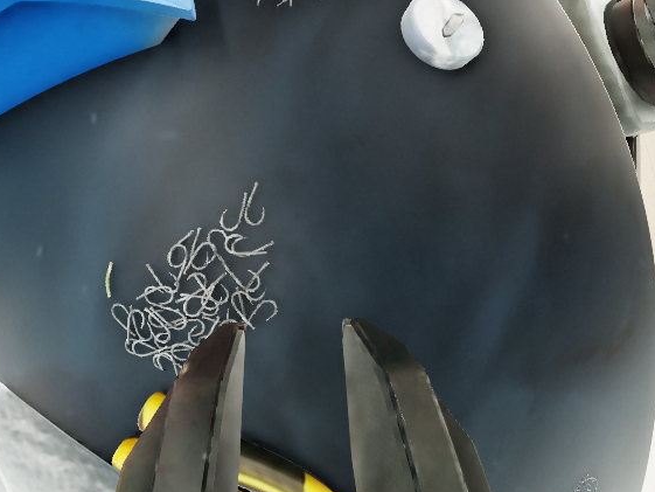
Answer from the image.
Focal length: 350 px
Q: At what distance from the camera does pixel (493, 39) appear? No need to be exact.
A: Pixel (493, 39) sits about 12 cm away.
Q: Tell me how far the end effector's fingertips are from pixel (360, 212). No need to be exact.
A: Pixel (360, 212) is 7 cm away.
Q: From the wrist camera, does pixel (388, 12) show up left or right of the gripper?
A: For pixel (388, 12), it's right.
Q: For the next grasp on pixel (493, 39), shift left or shift right?
A: From what I can see, right.
